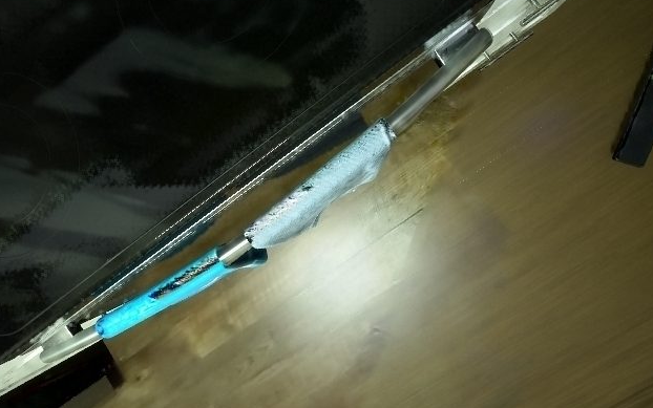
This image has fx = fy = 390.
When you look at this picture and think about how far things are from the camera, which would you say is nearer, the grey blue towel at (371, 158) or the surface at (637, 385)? grey blue towel at (371, 158)
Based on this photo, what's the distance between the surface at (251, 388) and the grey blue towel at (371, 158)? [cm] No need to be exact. 119
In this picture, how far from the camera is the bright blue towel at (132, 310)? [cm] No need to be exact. 51
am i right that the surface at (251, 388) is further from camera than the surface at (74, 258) Yes.
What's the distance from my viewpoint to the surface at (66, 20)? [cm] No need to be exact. 44
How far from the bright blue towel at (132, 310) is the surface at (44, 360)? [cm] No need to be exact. 16
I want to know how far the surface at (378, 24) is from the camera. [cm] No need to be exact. 39
